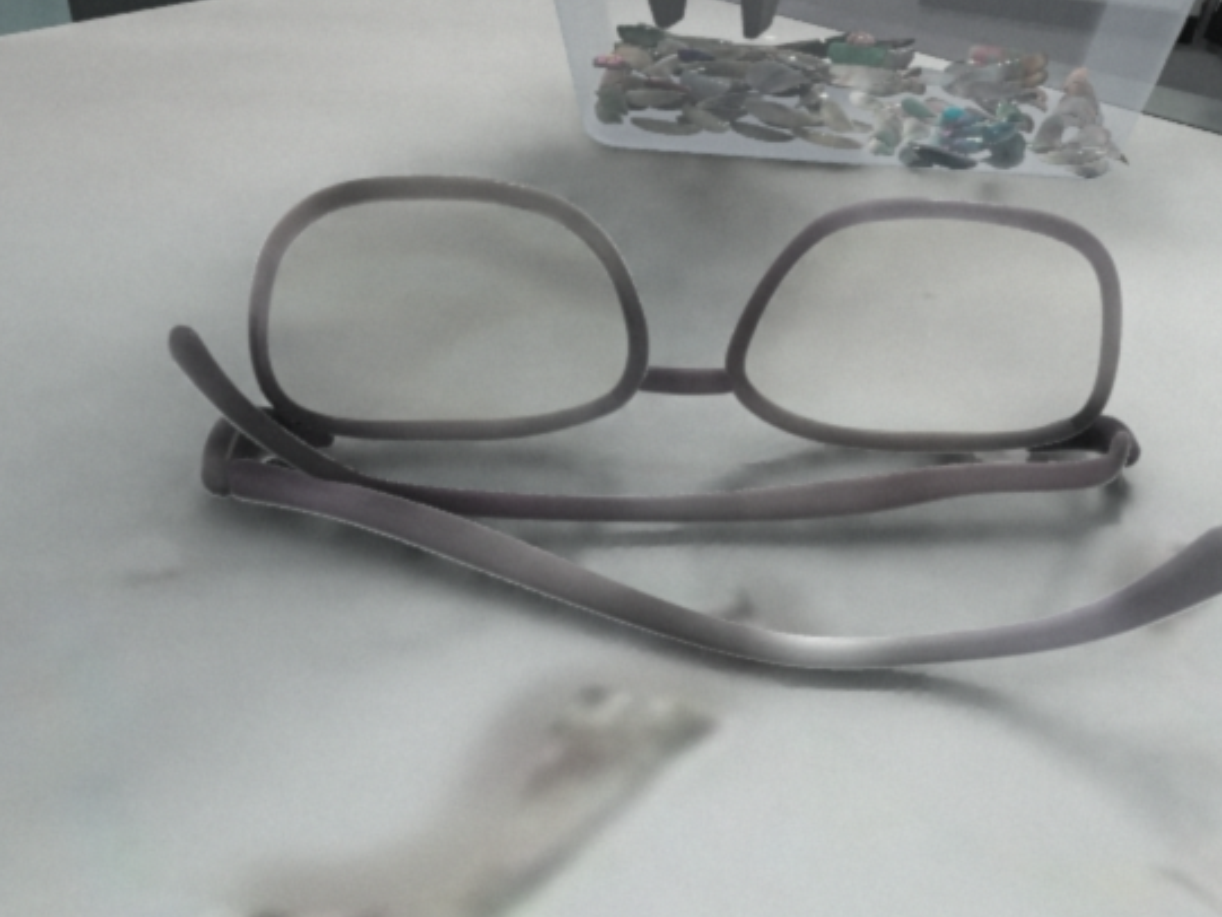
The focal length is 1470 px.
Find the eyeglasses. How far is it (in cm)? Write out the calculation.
Pixel: (1031, 335)
Edges: (210, 402), (1138, 444)
Span in pixels = √((1138 - 210)² + (444 - 402)²) = 929 px
Actual span ≈ 14.5 cm
Distance = focal length × actual span / span in pixels = 1470 × 14.5 / 929 = 22.9 cm
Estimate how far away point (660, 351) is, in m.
0.275
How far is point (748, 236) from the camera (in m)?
0.324
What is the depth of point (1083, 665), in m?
0.203
